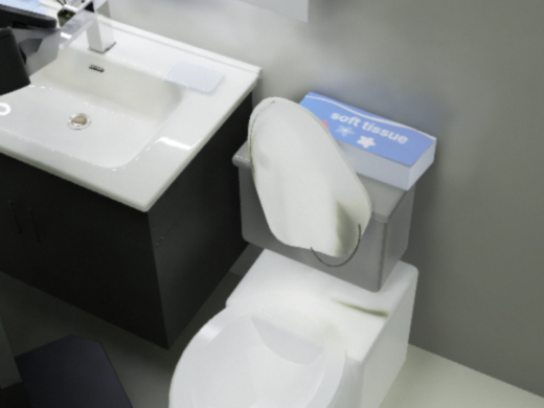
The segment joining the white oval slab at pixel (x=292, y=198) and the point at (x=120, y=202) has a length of forty centimetres.
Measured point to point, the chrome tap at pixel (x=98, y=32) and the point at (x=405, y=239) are ninety centimetres apart.
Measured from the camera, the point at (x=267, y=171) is two hundred thirty-four centimetres away.
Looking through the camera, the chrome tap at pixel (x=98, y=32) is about two hundred forty-five centimetres away.
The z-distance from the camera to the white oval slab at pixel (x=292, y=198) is two hundred thirty-four centimetres.
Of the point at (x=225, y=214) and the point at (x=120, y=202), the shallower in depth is the point at (x=120, y=202).
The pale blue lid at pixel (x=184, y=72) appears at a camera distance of two hundred forty-four centimetres.
